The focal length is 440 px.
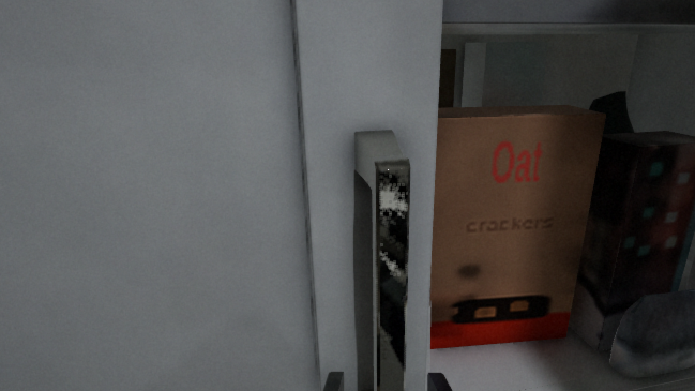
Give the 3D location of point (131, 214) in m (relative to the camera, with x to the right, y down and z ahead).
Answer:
(-0.086, 0.008, 0.182)

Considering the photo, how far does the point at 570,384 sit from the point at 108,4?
0.34m

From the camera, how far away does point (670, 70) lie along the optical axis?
0.48 meters

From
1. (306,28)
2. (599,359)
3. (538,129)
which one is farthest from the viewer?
(599,359)

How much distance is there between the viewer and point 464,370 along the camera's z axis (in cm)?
32.0

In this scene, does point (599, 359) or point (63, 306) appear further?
point (599, 359)

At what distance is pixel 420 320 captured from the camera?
214 millimetres

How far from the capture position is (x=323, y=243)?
0.630ft

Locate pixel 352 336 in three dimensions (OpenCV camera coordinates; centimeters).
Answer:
(0.3, 6.9, 21.0)

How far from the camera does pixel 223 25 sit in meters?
0.17

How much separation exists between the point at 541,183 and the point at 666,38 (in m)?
0.34

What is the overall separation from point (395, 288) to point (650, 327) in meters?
0.24

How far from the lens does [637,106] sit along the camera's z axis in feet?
1.74

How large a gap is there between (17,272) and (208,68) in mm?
112

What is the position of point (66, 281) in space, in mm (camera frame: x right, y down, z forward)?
(-115, 36, 186)

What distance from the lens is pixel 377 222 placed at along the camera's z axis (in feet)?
0.52

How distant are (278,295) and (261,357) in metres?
0.04

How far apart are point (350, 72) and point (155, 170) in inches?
3.38

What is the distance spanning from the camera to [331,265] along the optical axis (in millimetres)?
196

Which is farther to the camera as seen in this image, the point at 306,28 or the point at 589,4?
the point at 589,4

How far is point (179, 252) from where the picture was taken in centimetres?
19.1

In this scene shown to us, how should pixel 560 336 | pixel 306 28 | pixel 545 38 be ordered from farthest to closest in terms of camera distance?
1. pixel 545 38
2. pixel 560 336
3. pixel 306 28

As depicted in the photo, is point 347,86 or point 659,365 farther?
point 659,365
